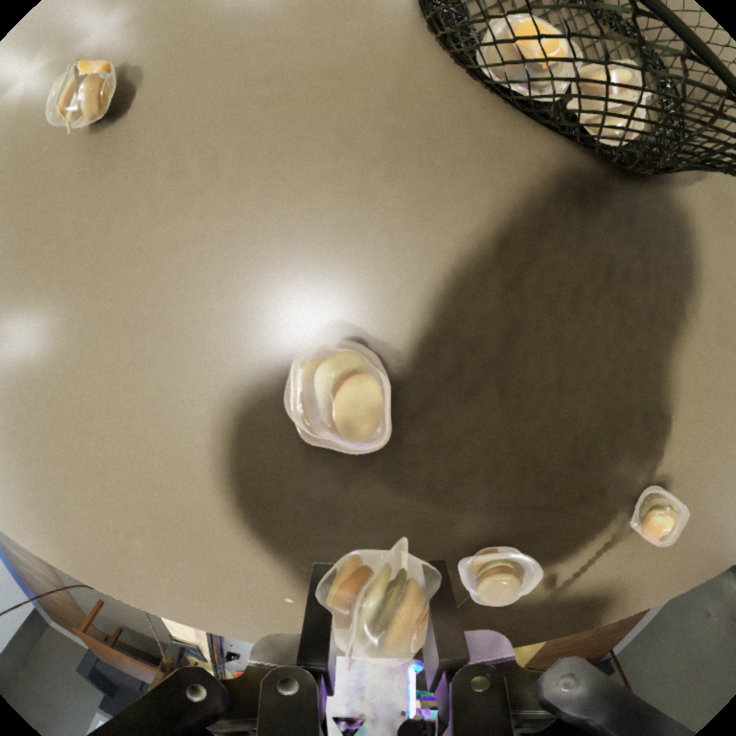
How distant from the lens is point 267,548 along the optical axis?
0.171 metres

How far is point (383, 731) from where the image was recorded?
0.208m

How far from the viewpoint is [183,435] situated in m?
0.150

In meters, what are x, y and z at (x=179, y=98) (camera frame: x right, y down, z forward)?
(-0.086, -0.124, 0.103)

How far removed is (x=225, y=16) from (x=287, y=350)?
17.3cm

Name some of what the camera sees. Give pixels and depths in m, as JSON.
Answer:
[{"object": "black wire mesh basket", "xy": [673, 162], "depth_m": 0.072}, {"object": "clear plastic food package", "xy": [387, 614], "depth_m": 0.065}]

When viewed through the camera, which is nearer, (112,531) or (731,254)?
(731,254)

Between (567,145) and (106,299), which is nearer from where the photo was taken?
(567,145)

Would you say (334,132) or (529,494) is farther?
(529,494)

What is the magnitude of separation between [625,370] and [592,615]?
0.247m

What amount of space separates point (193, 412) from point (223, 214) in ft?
0.300

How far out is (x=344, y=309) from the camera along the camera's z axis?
0.432ft

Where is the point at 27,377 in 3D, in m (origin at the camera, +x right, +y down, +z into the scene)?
(-0.227, 0.006, 0.144)

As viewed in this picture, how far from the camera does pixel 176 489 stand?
16.1 centimetres

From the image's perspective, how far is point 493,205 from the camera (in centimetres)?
11.8

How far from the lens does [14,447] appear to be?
0.535 feet

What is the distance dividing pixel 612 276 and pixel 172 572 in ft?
1.061

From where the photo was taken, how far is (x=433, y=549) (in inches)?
6.62
